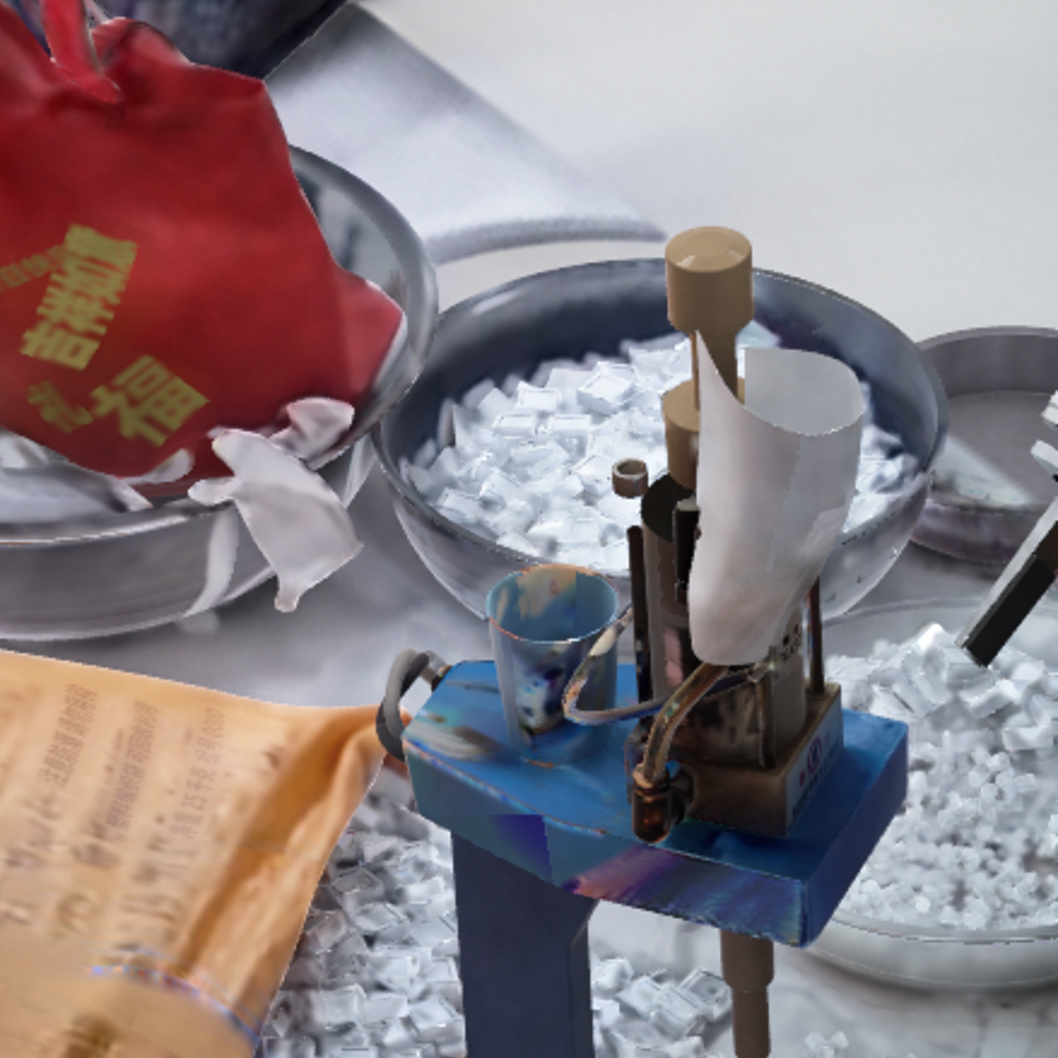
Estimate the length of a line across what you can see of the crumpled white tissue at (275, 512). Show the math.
Physical span ≈ 8.2 cm
Edge pixels: (216, 436), (325, 575)
Span in the image = √((325 - 216)² + (575 - 436)²) = 177 px
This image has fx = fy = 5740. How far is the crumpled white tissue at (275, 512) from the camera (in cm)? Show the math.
Distance = focal length · physical span / span in the image = 5740 · 8.2 / 177 = 265.9 cm
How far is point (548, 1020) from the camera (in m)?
2.218
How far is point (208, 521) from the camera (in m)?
2.655
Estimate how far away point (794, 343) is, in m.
2.810
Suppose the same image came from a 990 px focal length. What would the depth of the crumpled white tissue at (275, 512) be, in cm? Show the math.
Distance = focal length · physical span / span in the image = 990 · 8.2 / 177 = 45.9 cm
